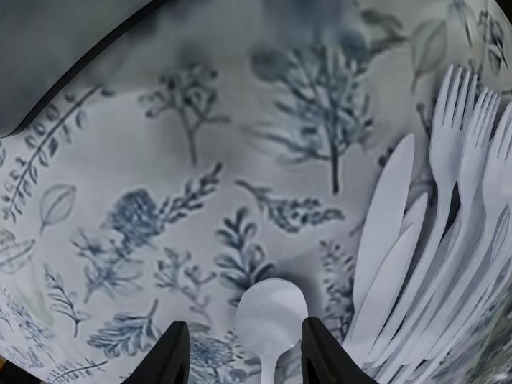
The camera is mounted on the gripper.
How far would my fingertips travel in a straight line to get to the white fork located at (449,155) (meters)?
0.11
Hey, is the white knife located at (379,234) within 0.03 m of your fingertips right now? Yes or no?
no
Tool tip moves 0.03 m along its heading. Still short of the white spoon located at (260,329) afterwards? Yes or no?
no
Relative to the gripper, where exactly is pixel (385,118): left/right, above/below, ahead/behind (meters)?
0.05 to the right / 0.07 up / 0.03 forward
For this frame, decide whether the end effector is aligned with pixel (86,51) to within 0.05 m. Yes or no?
no
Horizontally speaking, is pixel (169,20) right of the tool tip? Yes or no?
no
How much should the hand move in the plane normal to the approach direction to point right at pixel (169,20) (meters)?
0.03 to the left / 0.11 up
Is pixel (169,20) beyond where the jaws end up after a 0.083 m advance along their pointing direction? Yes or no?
no
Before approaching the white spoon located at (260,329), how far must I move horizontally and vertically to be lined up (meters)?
0.01 to the right / 0.02 down
